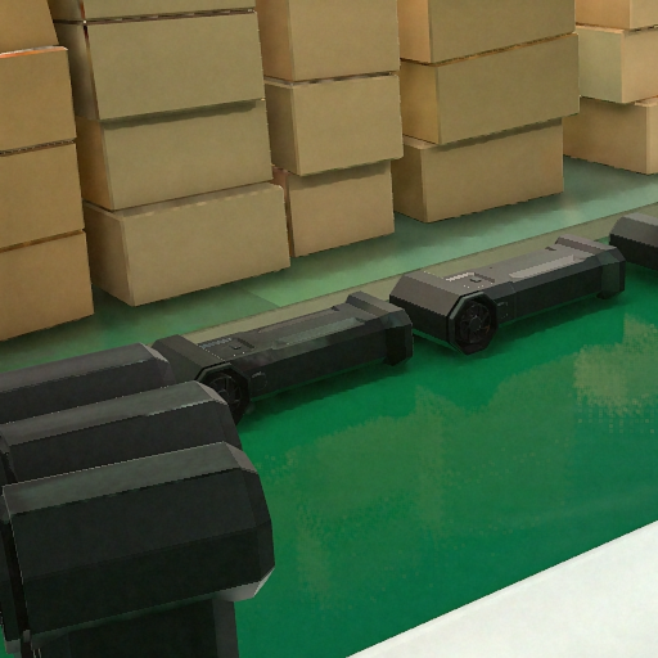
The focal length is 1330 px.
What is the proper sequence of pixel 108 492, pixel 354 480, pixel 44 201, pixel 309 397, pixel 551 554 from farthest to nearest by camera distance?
pixel 44 201 → pixel 309 397 → pixel 354 480 → pixel 551 554 → pixel 108 492

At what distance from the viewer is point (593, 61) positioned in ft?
3.71

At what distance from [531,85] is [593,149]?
161 millimetres

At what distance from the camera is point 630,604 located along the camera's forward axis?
1.780 feet

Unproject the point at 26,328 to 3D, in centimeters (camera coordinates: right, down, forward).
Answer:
(-19.7, 0.0, 86.6)

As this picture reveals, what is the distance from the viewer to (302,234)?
0.98m

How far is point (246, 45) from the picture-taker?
2.964 ft

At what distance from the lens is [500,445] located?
2.346ft

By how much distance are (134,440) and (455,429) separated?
1.293ft

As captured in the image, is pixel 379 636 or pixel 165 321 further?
pixel 165 321

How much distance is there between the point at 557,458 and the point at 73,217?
360 millimetres

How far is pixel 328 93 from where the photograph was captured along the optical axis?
3.089ft

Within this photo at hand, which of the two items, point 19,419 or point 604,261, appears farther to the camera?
point 604,261

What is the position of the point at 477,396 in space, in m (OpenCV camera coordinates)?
(0.086, 0.039, 0.776)

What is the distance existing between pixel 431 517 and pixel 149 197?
35.9 cm

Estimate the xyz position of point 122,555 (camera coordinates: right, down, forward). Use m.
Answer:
(-0.049, 0.054, 0.319)

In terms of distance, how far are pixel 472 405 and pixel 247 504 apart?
0.45 meters

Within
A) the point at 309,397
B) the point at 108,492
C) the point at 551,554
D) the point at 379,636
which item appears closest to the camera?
the point at 108,492

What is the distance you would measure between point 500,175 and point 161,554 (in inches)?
30.85

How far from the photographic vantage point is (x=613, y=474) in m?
0.68

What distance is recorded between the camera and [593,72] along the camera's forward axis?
1.14m

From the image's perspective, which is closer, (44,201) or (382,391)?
(382,391)

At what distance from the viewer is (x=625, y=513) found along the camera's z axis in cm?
63.8
